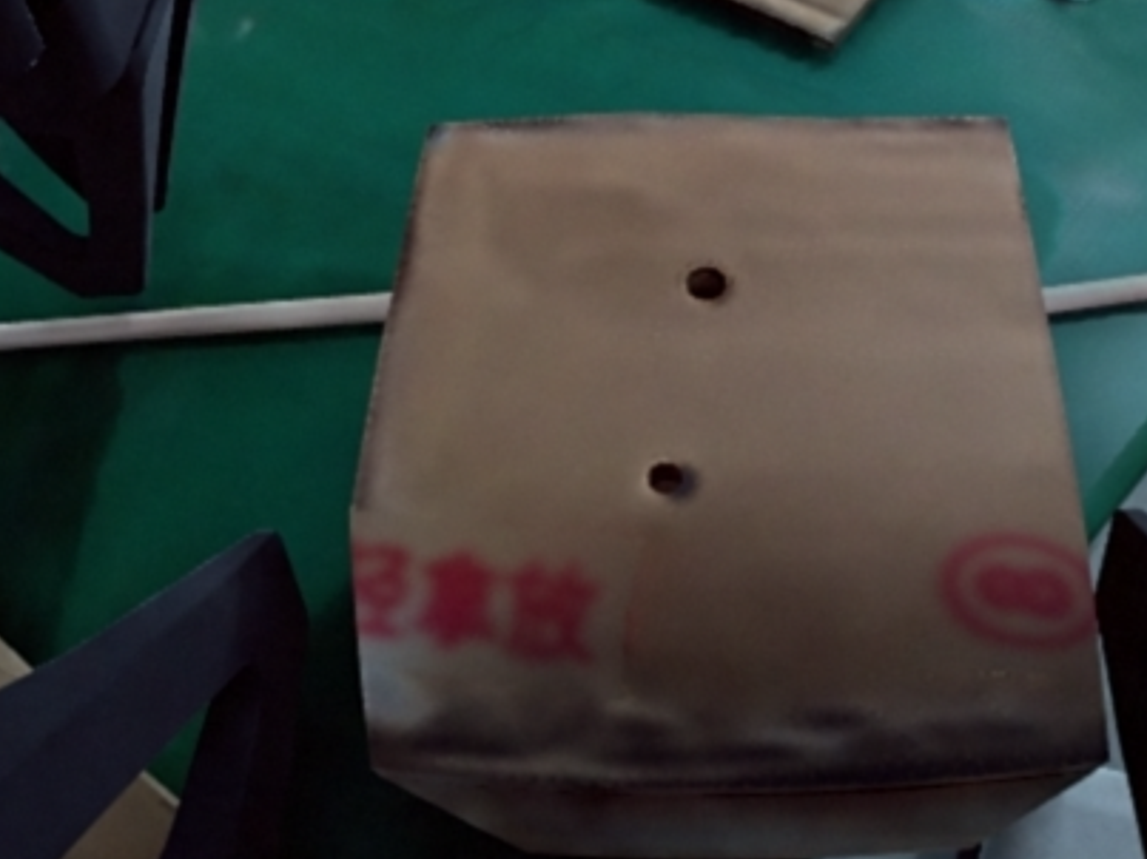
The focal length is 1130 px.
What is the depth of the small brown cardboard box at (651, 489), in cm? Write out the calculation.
Real span ≈ 7.1 cm
Edge pixels: (350, 507), (1072, 465)
Span in the image = √((1072 - 350)² + (507 - 465)²) = 723 px
Depth = focal length × real span / span in the image = 1130 × 7.1 / 723 = 11.1 cm
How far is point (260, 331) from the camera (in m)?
0.20
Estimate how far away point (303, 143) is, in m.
0.23
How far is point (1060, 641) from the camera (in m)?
0.10
